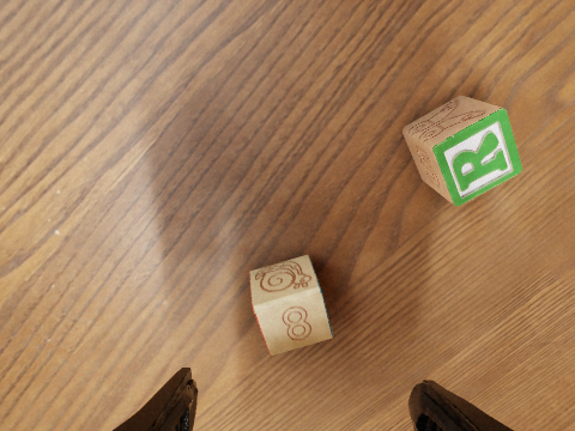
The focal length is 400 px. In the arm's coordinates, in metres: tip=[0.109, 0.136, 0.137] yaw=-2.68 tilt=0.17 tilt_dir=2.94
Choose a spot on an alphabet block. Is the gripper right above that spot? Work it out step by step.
Alphabet block: pixel (280, 309)
Where the gripper would land: (289, 318)
Offset right in the picture: about -0.004 m
Offset up in the picture: about 0.005 m
Picture right, in the arm's axes = (cos(yaw), sin(yaw)) = (cos(-2.68), sin(-2.68)) = (-0.895, -0.445)
Picture up, in the arm's axes = (-sin(yaw), cos(yaw)) = (0.445, -0.895)
Move = offset right * picture right + offset up * picture up = -0.004 * (-0.895, -0.445) + 0.005 * (0.445, -0.895) = (0.006, -0.003) m
Goal = tip + move = (0.109, 0.136) + (0.006, -0.003) = (0.115, 0.133) m
Length of the move = sqrt(0.006^2 + (-0.003)^2) = 0.007 m
Lined up (within 0.02 m)? 0.007 < 0.02, so yes
